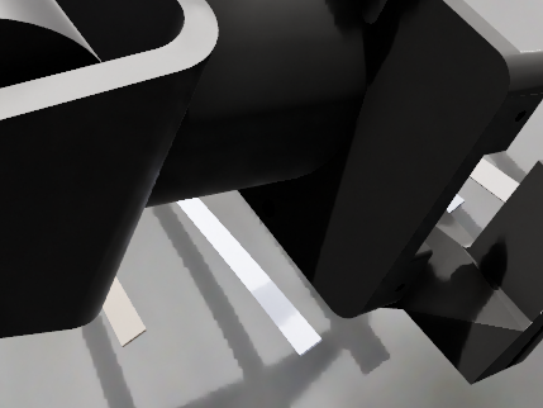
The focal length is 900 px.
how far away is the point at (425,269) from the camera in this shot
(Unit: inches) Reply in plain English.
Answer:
It's roughly 7.3 in from the lens.
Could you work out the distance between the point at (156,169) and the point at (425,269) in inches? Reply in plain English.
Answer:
My estimate is 3.0 in.
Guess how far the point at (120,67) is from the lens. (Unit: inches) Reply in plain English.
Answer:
That's 4.4 in.
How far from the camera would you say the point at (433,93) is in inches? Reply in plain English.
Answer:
The depth is 6.1 in.
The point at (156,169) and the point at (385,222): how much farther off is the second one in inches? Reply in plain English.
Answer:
The point at (385,222) is farther by 1.5 in.
